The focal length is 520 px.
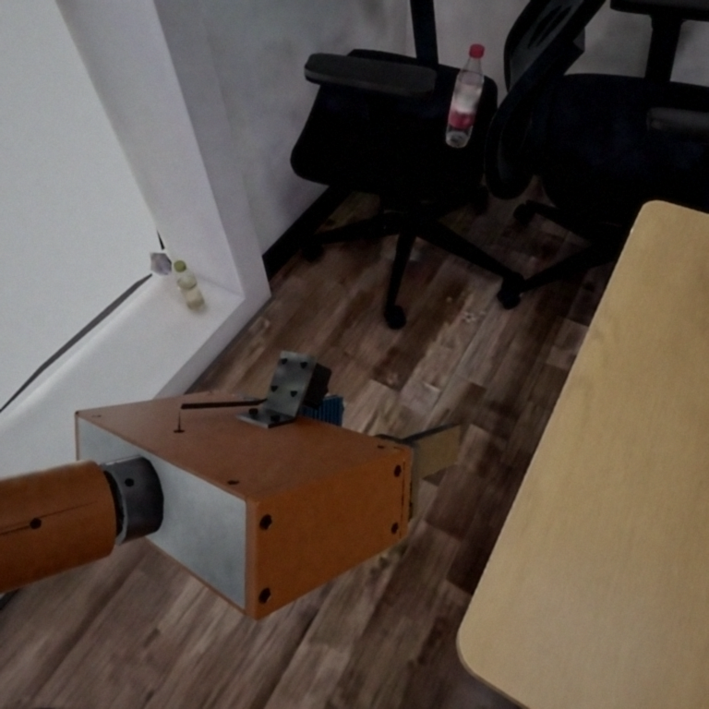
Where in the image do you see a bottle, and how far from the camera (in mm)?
(465, 115), 1167 mm

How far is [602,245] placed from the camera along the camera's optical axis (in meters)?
1.468

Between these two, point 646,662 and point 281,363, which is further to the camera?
point 646,662

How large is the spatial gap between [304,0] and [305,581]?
1.421 meters

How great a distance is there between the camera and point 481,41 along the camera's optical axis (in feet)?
5.399

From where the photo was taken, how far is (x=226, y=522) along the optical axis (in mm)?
185

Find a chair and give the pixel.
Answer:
(385, 111)

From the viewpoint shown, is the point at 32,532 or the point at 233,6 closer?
the point at 32,532

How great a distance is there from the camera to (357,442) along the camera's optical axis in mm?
240

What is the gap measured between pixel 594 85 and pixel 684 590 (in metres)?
1.358

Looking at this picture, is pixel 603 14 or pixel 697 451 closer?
pixel 697 451

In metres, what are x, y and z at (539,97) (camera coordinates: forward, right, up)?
(1.160, 0.411, 0.570)

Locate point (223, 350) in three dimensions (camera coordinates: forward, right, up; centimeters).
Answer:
(147.4, -36.8, 1.2)

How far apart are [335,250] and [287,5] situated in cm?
68.0

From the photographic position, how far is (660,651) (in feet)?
1.266

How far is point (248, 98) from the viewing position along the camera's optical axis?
48.43 inches

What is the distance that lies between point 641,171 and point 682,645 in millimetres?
1058

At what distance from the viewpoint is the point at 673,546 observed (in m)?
0.428

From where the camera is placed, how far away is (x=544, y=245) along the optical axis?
1.668m
